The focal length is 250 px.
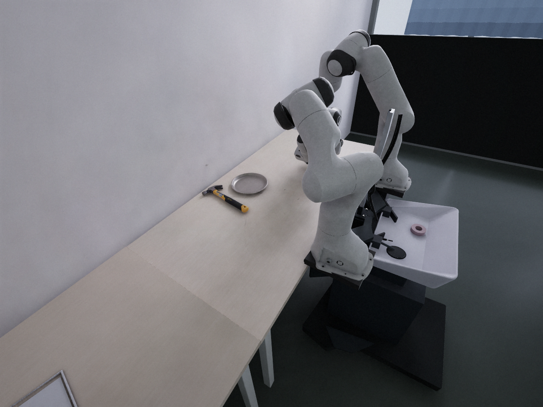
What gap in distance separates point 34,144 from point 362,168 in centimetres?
91.8

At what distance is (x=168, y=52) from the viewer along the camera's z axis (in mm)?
964

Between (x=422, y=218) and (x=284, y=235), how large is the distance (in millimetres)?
659

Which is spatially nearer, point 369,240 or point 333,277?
point 333,277

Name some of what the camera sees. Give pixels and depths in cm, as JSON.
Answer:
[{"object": "silver metal plate", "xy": [238, 185], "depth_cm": 140.5}]

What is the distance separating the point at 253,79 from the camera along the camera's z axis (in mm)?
1446

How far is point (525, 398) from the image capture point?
1.23 metres

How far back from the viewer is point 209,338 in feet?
2.52

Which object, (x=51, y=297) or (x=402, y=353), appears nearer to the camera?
(x=51, y=297)

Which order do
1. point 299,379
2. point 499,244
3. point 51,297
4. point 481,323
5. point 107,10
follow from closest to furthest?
point 107,10 < point 51,297 < point 299,379 < point 481,323 < point 499,244

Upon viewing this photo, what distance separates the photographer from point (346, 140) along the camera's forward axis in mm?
1789

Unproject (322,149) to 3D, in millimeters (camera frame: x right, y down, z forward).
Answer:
(140, -150, 700)

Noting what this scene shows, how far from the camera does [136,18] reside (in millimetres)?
835

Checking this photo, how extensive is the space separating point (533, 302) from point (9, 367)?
2.58m

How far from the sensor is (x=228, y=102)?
4.373 feet

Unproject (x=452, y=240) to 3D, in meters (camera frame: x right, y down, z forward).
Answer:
(0.713, 0.145, 1.001)

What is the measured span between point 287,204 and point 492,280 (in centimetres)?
160.3

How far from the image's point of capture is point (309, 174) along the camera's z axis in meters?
0.68
